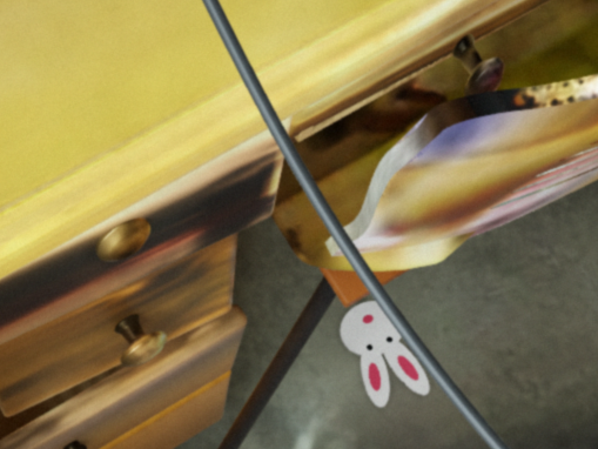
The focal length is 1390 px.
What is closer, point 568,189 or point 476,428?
point 476,428

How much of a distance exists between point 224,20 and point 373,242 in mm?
465

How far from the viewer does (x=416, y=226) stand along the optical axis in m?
0.778

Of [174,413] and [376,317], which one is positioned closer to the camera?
[174,413]

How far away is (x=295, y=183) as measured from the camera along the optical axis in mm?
922

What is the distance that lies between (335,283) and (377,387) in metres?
0.383

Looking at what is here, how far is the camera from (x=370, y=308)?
1.353 meters

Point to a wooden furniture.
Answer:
(495, 158)

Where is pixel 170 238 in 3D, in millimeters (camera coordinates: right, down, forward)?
(-64, 7, 691)

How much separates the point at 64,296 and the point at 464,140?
0.231 metres

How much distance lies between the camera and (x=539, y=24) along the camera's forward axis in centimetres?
95.8

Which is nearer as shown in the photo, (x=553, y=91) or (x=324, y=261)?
(x=553, y=91)

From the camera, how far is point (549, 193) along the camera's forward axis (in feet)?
2.839

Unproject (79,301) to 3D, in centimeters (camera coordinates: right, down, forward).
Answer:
(-11.2, 3.9, 70.8)

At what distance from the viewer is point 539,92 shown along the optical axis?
0.529 meters

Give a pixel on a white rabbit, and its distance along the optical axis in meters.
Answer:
(368,327), 1.345 meters

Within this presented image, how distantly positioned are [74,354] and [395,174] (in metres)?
0.258

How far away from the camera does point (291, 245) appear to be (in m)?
0.921

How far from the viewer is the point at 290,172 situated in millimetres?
923
